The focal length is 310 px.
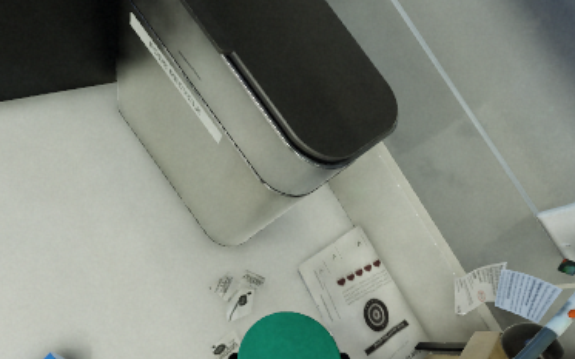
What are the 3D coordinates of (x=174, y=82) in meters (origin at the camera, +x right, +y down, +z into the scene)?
(-0.089, -0.073, 0.249)

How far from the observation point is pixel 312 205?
450 millimetres

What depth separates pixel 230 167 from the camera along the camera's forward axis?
249mm

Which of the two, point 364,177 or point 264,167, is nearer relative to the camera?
point 264,167

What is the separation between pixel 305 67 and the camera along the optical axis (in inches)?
8.67

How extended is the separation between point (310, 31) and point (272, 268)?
0.863ft

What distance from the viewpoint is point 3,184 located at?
0.289 metres

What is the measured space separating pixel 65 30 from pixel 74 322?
27.4cm

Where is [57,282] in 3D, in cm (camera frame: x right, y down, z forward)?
(-21.9, 10.0, 27.4)

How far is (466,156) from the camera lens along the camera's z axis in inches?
13.48

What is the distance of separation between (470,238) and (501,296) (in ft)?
0.383

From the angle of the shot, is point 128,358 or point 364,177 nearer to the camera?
point 128,358

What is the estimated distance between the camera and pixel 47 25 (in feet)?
0.931

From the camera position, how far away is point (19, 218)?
0.928 ft

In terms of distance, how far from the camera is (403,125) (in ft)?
1.259

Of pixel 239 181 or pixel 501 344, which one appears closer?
pixel 239 181

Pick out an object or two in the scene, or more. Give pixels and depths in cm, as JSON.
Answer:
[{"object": "printed paper sheet", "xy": [384, 315], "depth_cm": 41.7}, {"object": "silver bin", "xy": [255, 142], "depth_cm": 21.2}]

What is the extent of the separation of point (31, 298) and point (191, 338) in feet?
0.498
